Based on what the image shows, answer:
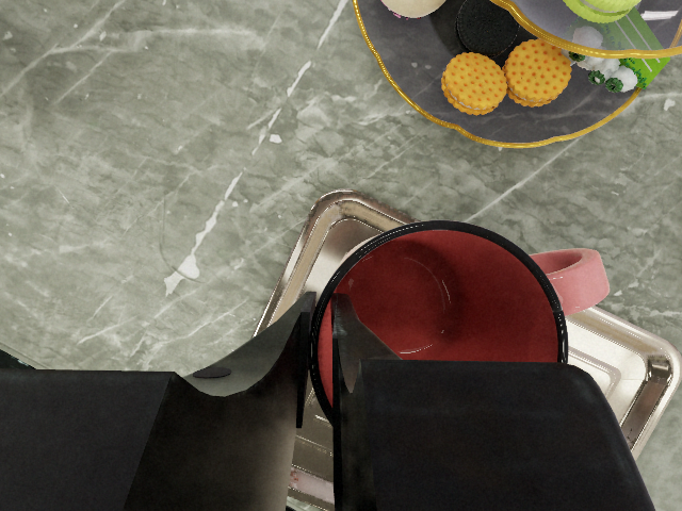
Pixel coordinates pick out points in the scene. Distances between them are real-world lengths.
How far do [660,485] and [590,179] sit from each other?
0.29 metres

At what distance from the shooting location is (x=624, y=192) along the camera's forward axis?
31.7 centimetres

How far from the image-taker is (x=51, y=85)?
0.30 m

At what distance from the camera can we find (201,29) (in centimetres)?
30.0

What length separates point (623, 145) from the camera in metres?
0.31

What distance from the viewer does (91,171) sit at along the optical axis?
1.021 ft

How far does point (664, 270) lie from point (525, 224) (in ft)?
0.42

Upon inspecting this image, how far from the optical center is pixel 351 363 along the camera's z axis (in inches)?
3.14

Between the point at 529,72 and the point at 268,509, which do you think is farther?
the point at 529,72

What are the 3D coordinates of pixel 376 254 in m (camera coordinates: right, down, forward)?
(0.022, 0.000, 0.236)

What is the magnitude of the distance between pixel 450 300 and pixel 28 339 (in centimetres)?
33.1

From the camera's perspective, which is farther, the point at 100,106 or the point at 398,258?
the point at 100,106

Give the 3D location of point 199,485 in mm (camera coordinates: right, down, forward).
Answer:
(-15, 24, 42)

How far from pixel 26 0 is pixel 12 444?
1.288ft

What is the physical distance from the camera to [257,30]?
0.987 feet

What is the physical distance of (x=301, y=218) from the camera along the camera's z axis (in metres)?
0.32

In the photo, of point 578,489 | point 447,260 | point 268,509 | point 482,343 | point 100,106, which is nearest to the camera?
point 578,489
